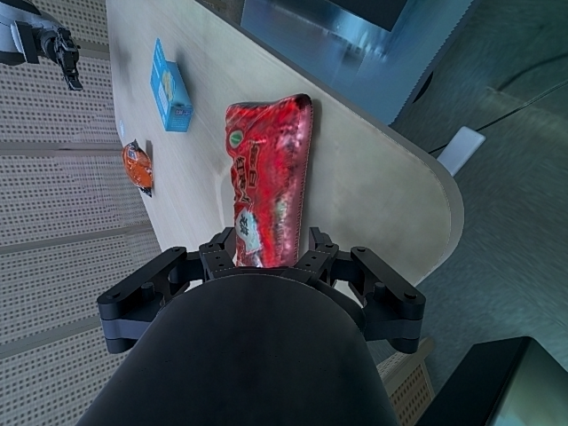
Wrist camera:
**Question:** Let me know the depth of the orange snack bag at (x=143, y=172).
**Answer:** ~754 mm.

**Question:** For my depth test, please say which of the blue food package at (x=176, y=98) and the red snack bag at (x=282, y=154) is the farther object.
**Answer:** The blue food package.

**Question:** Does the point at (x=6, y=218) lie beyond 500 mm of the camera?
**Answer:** Yes.

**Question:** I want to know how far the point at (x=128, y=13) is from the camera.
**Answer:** ~715 mm.

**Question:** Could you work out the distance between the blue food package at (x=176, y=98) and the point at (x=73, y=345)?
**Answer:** ~1349 mm.

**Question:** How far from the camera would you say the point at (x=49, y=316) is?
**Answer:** ~1201 mm.

